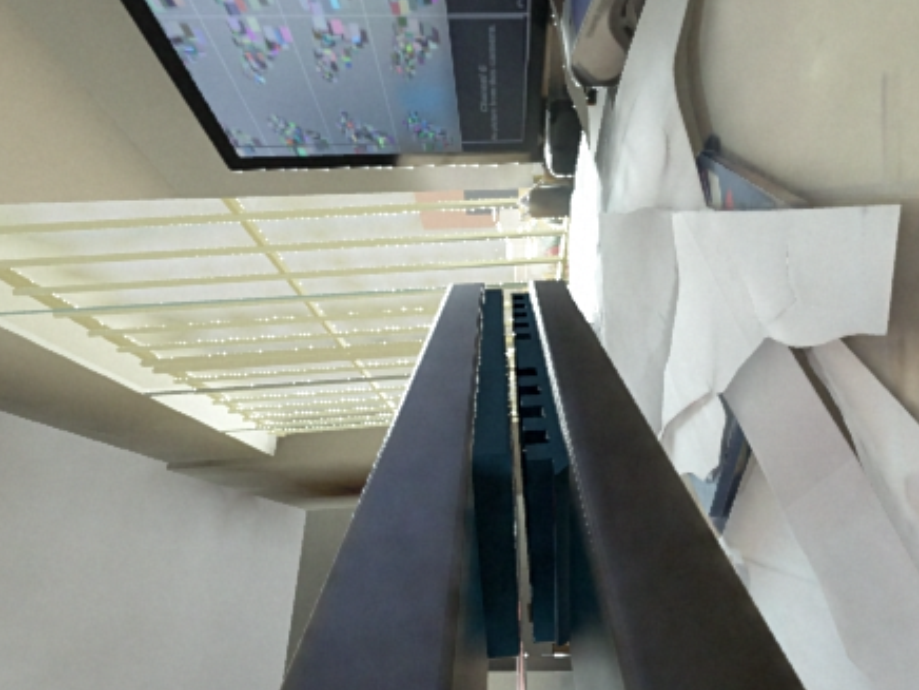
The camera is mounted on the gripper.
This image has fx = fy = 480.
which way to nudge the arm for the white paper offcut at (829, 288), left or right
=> Right.
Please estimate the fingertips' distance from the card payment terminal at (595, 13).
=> 38.6 cm.
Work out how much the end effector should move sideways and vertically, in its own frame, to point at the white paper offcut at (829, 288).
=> Right by 12.0 cm, down by 1.7 cm.
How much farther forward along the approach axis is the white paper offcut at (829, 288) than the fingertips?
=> 8.5 cm.
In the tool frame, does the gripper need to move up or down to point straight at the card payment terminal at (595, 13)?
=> Up.
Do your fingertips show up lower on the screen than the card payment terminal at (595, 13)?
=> Yes.
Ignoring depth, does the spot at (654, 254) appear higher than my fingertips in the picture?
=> Yes.
